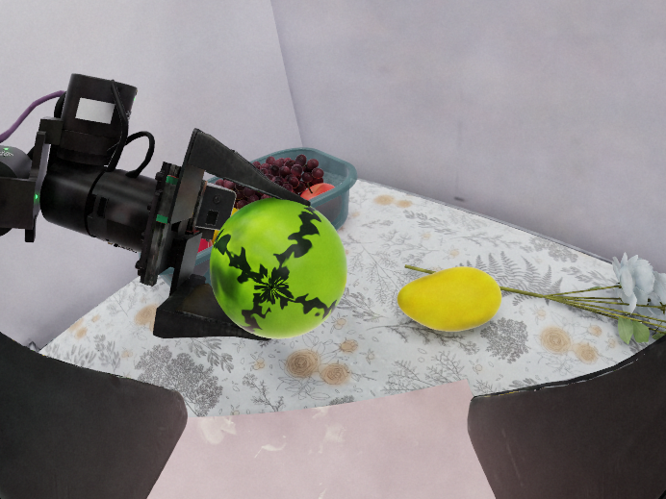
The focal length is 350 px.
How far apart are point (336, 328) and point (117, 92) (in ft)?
1.090

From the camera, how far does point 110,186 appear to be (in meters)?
0.211

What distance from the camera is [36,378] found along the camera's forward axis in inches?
1.64

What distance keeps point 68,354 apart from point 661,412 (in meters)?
0.640

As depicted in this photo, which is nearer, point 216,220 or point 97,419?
point 97,419

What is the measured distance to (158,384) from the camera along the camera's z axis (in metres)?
0.375

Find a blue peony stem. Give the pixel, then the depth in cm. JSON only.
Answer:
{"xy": [630, 293], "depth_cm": 28.6}

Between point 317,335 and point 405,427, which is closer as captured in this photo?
point 405,427

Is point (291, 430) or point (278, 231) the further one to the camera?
point (291, 430)

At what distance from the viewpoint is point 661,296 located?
0.877 ft

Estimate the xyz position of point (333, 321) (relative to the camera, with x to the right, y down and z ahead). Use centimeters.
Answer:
(0.0, 8.7, 41.7)

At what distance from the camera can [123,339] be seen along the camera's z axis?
0.446 m

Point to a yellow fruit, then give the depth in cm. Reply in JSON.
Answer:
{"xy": [430, 302], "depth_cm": 33.4}

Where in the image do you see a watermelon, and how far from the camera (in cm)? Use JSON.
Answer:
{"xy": [279, 294], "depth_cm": 17.4}

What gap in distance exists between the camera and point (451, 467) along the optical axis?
249 mm

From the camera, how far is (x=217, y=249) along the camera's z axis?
0.613 feet

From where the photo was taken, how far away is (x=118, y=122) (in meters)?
0.211

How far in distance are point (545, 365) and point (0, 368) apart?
0.401 metres

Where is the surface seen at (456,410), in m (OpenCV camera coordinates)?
(0.117, 0.153, 0.293)

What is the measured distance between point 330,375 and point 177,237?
0.697 ft
